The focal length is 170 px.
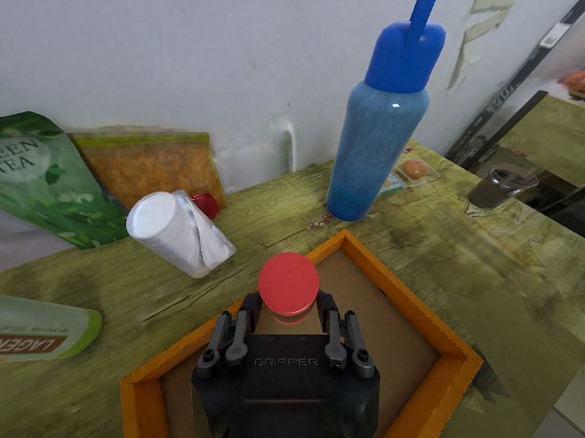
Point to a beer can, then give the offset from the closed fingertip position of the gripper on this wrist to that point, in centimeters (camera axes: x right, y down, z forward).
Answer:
(35, 330), offset (-30.5, 5.4, 0.4)

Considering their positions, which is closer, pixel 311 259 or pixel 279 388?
pixel 279 388

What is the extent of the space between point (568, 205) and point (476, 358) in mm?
848

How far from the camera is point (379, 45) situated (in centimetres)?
19.5

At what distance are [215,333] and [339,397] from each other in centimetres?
7.3

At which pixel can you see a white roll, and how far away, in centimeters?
[184,245], 25.1 centimeters

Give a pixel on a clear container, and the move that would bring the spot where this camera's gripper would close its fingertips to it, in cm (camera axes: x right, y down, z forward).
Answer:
(502, 174), offset (50.1, -18.5, 20.6)

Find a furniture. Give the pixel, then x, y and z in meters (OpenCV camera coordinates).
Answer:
[545, 119], at (0.894, -0.351, 0.608)

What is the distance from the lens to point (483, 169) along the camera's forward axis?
841mm

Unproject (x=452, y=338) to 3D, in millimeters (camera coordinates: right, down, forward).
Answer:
(214, 161, 230)

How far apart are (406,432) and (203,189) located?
18.54 inches

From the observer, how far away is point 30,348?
0.676ft

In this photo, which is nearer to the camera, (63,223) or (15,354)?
(15,354)

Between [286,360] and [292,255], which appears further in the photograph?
[292,255]

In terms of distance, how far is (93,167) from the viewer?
28.6cm

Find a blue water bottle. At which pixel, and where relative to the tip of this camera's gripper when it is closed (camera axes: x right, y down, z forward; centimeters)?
[384, 112], offset (11.7, -21.2, 1.1)

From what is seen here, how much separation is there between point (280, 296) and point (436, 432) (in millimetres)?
232

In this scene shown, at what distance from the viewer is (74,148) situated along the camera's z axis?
0.826ft

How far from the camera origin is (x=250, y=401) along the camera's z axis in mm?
67

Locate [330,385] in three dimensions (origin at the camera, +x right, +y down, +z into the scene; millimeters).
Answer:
(17, 76, 79)

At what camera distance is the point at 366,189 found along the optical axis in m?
0.31

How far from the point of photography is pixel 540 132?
62.2 cm
